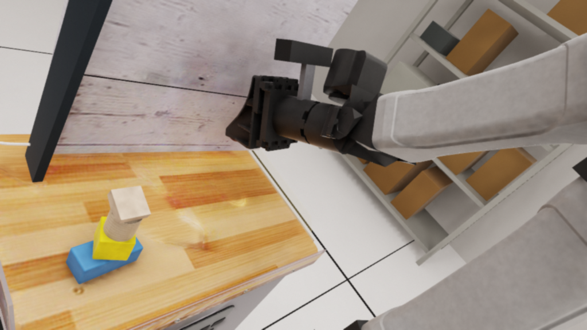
- Guess how far the beige wooden cylinder near x=129, y=230 is from the lens. Answer in cm.
- 35.1 centimetres
- Which has the larger depth value, the blue rectangular block near x=94, y=269 or point x=407, y=260?
- Point x=407, y=260
- Say the depth of the beige block near x=133, y=200. Answer in cm.
- 34.7 centimetres
- What is the Euclidean distance between the beige wooden cylinder near x=129, y=230 and the beige block near x=133, y=200 in cm?
- 3.0 centimetres
- how far between point x=7, y=36 and point x=372, y=177
Answer in cm.
- 209.7 centimetres
- Tell me how far into the scene the yellow cube block near x=116, y=252 sits, measured from the camera. Answer in cm.
- 36.6 centimetres
- Work out how far point x=418, y=278 is from the camera's viewpoint. Answer in cm.
- 208.3 centimetres
